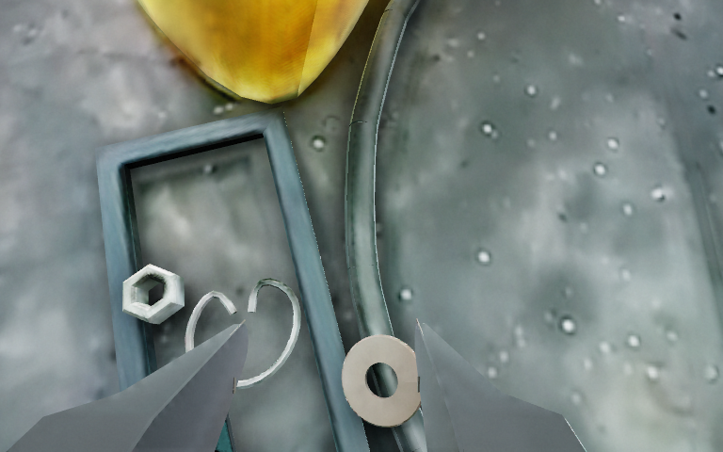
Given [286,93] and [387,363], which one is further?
[286,93]

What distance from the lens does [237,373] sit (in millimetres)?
72

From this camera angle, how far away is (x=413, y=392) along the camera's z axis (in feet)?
0.338

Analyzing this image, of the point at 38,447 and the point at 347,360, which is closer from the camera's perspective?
the point at 38,447

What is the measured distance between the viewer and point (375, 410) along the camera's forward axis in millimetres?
106

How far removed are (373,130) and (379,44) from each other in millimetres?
33

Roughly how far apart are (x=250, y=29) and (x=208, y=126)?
37 mm

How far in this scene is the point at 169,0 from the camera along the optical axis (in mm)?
128

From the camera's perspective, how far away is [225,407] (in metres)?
0.065

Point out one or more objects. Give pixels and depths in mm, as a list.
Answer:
- small nut (171, 302): 109 mm
- small washer (354, 392): 109 mm
- small wire ring (263, 376): 110 mm

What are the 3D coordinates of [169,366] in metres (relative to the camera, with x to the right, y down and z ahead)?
(-0.027, 0.020, 0.056)

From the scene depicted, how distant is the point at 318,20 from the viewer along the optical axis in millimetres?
109

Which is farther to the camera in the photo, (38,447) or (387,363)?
(387,363)

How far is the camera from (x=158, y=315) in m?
0.109

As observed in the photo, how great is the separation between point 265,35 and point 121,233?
0.074 meters

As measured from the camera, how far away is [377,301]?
0.372 ft

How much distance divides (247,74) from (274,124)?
0.018m

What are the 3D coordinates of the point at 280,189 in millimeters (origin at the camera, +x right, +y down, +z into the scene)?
(-26, -12, 129)
